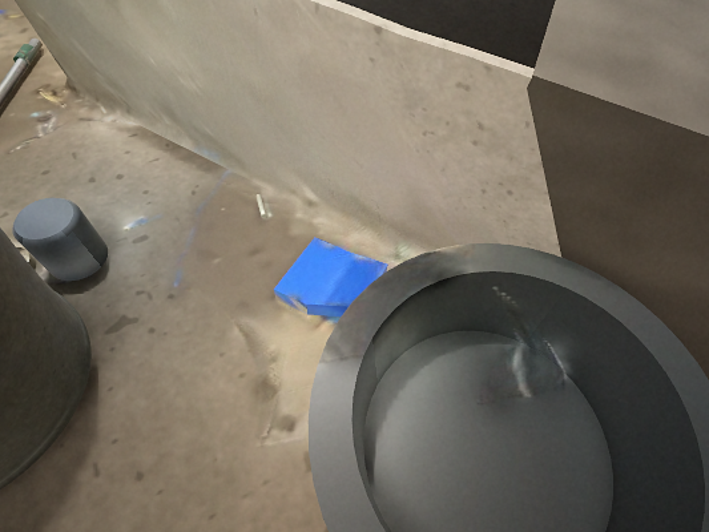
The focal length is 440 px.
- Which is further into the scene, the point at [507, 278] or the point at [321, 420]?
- the point at [507, 278]
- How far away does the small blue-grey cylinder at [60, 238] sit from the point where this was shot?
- 39.7 centimetres
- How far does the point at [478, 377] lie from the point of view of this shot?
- 39.3 centimetres
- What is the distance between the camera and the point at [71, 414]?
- 36.8 centimetres
